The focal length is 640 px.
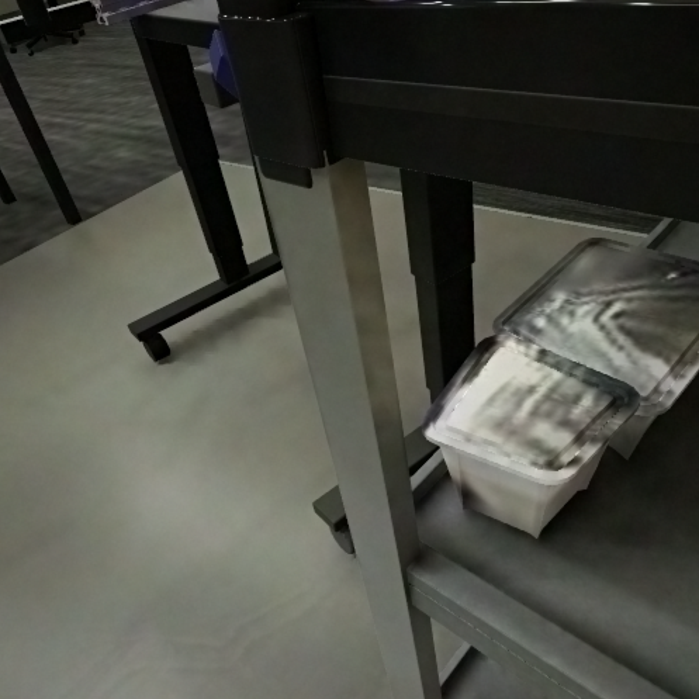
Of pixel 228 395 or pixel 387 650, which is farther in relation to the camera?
pixel 228 395

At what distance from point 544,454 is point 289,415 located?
3.213 feet

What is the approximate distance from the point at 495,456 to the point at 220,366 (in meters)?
1.189

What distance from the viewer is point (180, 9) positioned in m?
0.671

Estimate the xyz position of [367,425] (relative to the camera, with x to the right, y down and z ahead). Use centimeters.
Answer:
(1.0, 4.2, 34.5)

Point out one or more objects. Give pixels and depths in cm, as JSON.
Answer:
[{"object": "rectangular container", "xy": [526, 443], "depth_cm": 39.9}]

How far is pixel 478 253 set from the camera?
1735mm

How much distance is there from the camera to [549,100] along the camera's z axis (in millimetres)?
184

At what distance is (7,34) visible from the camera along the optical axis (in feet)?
3.740

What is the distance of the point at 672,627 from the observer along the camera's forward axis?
384mm

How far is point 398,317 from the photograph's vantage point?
155.7cm

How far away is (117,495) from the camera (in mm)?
1227

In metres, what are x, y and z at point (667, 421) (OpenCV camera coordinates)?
(0.262, 0.059, 0.519)

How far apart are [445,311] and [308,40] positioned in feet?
2.386

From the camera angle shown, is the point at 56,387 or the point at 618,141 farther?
the point at 56,387

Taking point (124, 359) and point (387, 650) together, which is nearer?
point (387, 650)

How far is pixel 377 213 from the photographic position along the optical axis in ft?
6.668

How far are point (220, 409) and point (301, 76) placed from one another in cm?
120.2
